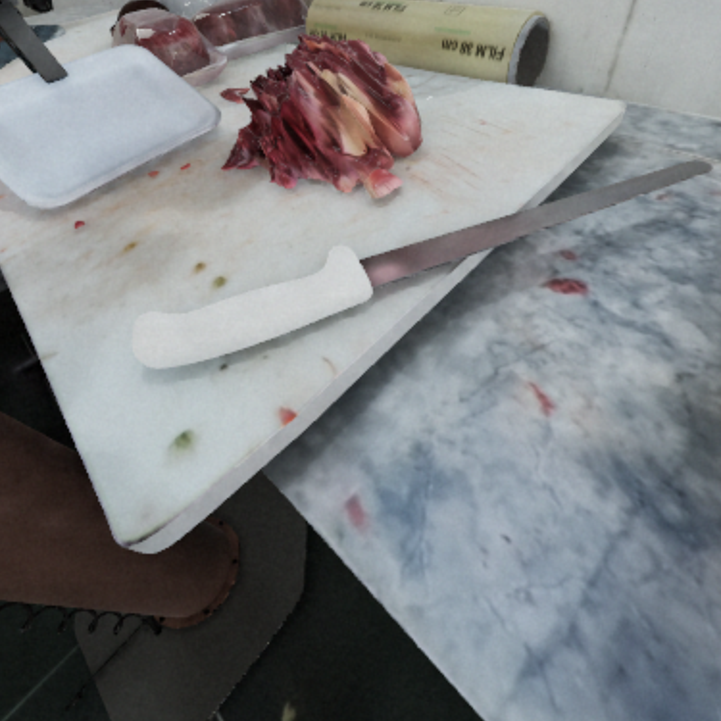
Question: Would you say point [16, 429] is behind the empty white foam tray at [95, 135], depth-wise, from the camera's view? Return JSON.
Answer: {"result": true}

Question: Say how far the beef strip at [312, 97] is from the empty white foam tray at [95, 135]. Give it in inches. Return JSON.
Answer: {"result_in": 10.4}

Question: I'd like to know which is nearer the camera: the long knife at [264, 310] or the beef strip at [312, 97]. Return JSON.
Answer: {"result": "long knife"}

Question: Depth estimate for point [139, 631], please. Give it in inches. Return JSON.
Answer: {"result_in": 40.9}

